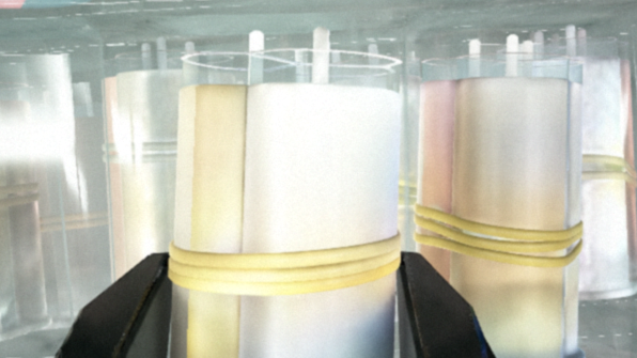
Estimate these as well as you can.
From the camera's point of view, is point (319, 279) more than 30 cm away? no
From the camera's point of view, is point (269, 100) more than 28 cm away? no
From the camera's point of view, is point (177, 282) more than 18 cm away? no
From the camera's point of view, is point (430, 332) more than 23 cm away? no
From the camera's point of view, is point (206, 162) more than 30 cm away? no
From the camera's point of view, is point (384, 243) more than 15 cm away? no
